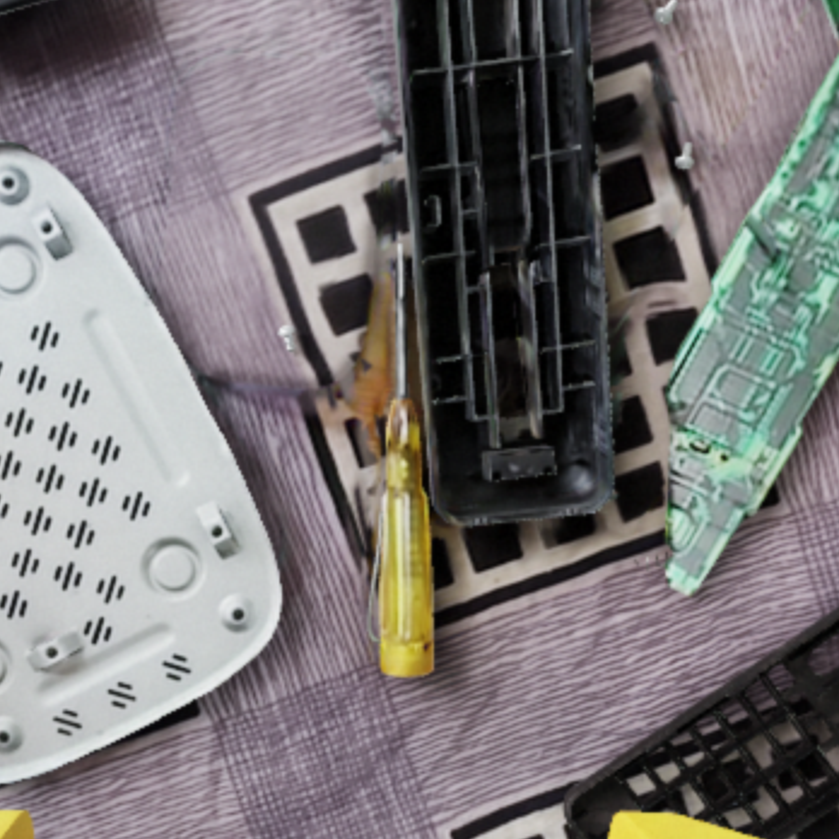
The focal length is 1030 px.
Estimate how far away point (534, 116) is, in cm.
28.5
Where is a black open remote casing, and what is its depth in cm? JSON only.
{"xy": [483, 167], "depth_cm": 27.5}
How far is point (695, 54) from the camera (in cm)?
28.9
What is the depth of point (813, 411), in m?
0.300
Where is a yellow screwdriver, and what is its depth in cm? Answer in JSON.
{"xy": [406, 635], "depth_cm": 29.3}
